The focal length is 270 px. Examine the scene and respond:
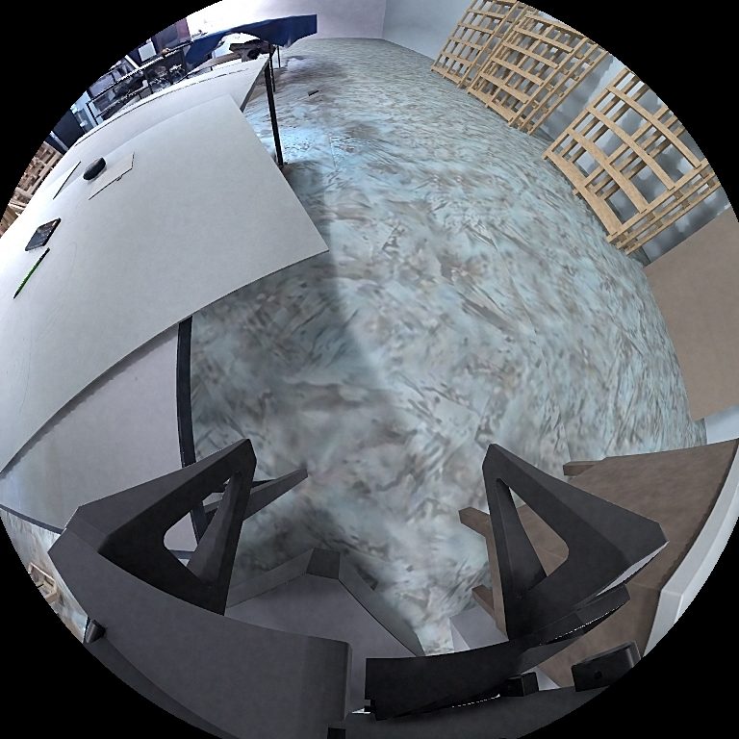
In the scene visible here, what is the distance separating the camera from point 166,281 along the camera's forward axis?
0.230 meters

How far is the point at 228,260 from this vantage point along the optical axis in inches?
9.49

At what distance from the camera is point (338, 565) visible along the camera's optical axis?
0.654m

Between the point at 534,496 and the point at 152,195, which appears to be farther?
the point at 152,195

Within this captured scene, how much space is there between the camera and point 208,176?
28.4 centimetres

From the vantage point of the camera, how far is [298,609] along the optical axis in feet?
1.718

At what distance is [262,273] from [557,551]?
2.135 ft

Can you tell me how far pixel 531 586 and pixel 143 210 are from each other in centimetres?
54.7

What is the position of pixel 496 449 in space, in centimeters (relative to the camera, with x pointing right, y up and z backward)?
(4.9, -3.1, -9.6)

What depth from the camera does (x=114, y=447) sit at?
18.6cm

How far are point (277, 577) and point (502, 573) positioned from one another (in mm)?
826

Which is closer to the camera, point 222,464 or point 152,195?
point 222,464

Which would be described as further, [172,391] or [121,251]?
[121,251]

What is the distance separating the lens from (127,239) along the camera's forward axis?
0.246 m

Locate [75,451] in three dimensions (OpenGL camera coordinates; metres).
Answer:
(-0.342, -0.096, -0.174)

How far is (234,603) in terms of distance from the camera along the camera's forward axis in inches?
20.23

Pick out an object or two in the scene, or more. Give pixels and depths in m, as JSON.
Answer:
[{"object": "large light grey sheet", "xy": [222, 194], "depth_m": 0.271}]

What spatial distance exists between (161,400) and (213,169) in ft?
1.133
